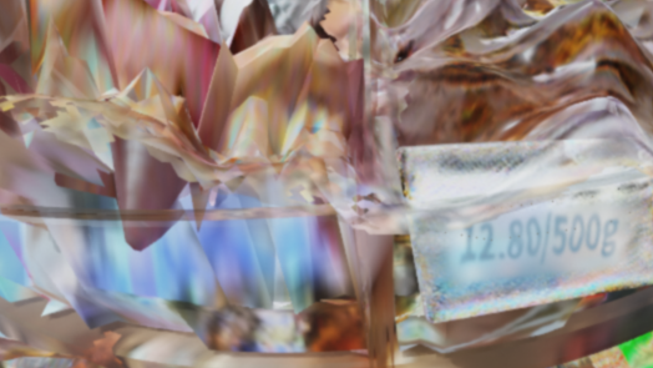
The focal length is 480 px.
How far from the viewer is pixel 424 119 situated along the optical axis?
0.494 ft

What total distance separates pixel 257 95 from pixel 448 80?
58 millimetres

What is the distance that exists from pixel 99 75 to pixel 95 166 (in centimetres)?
6.1

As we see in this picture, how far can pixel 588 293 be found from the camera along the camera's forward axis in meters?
0.142

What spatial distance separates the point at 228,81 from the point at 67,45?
3.7 centimetres

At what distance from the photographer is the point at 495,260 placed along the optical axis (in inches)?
5.46

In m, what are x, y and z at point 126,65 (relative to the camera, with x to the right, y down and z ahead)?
(-0.063, -0.040, 0.170)

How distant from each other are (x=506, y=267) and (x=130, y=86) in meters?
0.114

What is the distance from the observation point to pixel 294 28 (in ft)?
0.704

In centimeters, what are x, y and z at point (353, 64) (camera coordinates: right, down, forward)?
(0.8, -3.4, 13.4)

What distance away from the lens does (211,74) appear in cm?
16.3

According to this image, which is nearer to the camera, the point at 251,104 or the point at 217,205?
the point at 251,104

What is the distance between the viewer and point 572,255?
139 mm

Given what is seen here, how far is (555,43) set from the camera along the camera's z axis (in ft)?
0.488

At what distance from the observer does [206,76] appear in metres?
0.164
